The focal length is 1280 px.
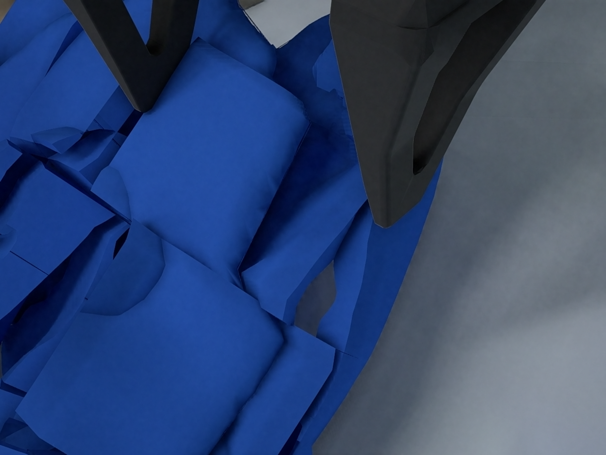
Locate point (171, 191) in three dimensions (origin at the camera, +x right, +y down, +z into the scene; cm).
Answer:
(-3.3, -0.9, 32.0)

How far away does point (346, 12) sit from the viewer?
230mm

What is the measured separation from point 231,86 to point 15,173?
8.1 centimetres

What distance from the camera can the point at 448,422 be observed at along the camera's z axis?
0.37 meters

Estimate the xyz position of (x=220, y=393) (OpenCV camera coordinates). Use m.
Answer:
(-0.020, 0.040, 0.309)

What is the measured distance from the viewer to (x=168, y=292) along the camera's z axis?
31.1 centimetres

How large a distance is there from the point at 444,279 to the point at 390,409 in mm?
42

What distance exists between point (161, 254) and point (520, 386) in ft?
0.39

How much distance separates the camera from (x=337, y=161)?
0.34 metres

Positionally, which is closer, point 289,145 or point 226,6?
point 289,145

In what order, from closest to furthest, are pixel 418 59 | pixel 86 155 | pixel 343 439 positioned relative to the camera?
1. pixel 418 59
2. pixel 86 155
3. pixel 343 439

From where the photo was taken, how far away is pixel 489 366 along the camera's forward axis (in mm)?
371

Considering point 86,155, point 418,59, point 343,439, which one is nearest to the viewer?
point 418,59

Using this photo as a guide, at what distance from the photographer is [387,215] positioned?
0.949 ft

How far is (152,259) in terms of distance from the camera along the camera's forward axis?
309 mm

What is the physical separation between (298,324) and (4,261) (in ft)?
0.31

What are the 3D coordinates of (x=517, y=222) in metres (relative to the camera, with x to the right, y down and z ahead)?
(0.064, -0.001, 0.383)

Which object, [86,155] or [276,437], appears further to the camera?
[86,155]

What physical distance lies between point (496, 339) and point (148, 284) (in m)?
0.11

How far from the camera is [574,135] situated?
0.39 m

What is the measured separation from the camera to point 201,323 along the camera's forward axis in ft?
1.02

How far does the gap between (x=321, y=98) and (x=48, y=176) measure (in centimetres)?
7.7
